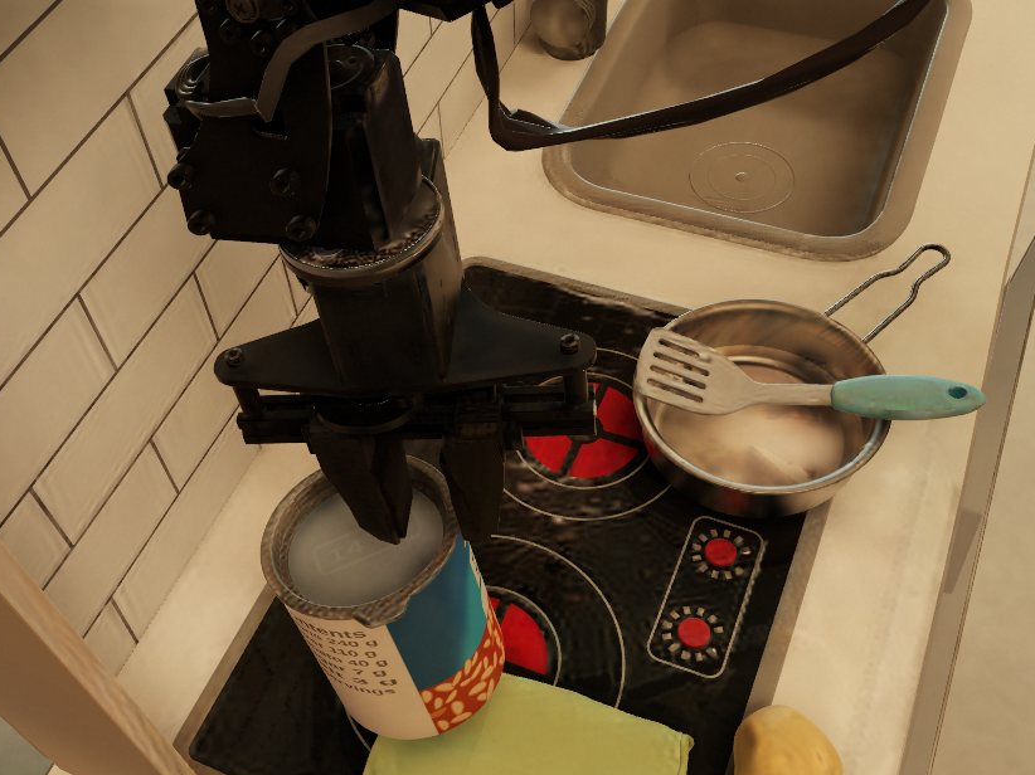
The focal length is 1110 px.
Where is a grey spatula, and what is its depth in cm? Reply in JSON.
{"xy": [887, 403], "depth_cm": 41.4}
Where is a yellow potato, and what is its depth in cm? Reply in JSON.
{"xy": [793, 760], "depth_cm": 35.5}
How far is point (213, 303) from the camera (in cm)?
41.2
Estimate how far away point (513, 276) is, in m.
0.523
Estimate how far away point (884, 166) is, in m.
0.632
